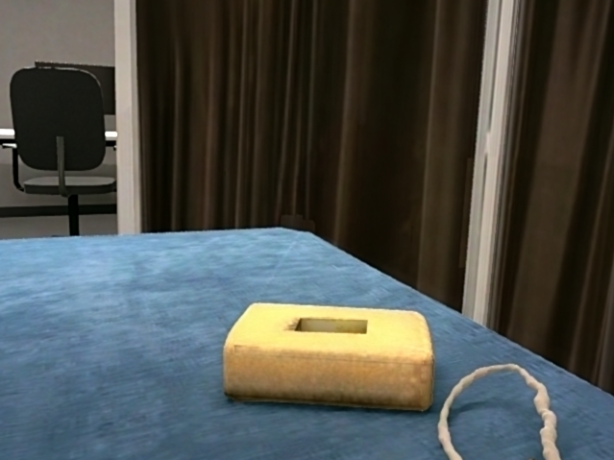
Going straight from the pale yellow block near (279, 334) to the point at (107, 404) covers 9.0 cm.
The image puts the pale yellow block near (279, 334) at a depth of 30.1 cm.
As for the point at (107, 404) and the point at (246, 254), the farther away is the point at (246, 254).
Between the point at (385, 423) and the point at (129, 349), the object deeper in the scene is the point at (129, 349).
